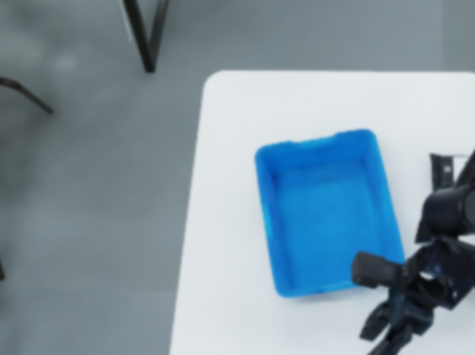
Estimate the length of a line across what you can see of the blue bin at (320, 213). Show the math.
Real size ≈ 23.9 cm
Edge pixels: (265, 224), (391, 201)
Size in the image = √((391 - 265)² + (224 - 201)²) = 128 px
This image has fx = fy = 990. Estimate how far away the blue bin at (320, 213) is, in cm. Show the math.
Distance from the camera = focal length × real size / size in the image = 990 × 23.9 / 128 = 184.9 cm
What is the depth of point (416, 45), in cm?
301.9
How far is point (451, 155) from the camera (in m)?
1.929
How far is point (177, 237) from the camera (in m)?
2.742
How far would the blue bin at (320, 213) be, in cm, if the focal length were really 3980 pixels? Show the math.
Distance from the camera = focal length × real size / size in the image = 3980 × 23.9 / 128 = 743.1 cm
